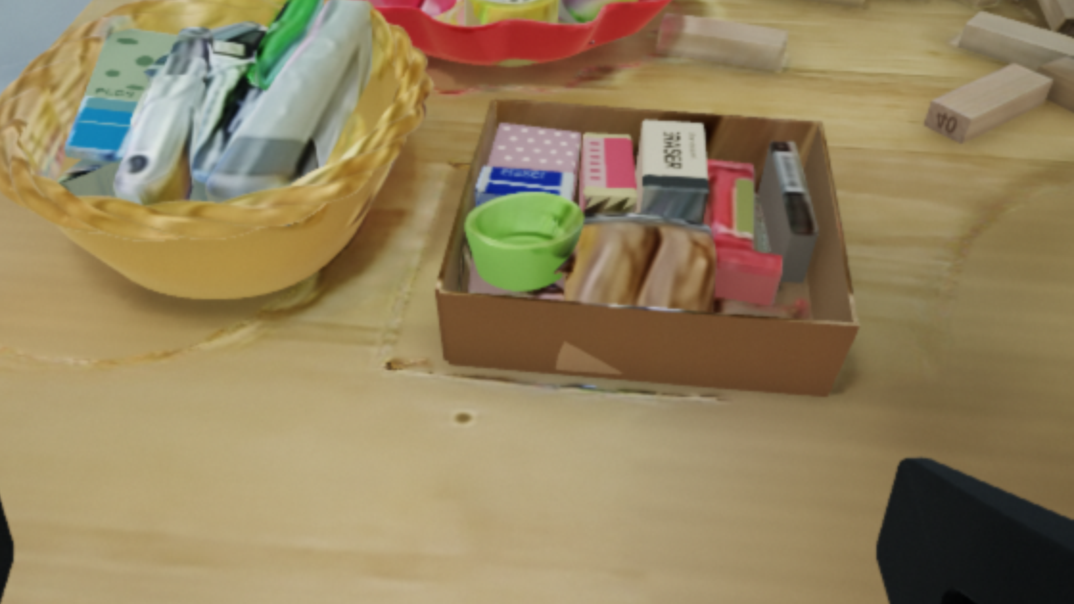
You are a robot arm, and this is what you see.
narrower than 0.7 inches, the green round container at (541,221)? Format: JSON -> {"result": false}
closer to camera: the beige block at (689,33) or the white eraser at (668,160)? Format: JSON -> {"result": "white eraser"}
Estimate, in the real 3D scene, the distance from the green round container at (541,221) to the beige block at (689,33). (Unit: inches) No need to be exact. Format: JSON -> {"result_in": 8}
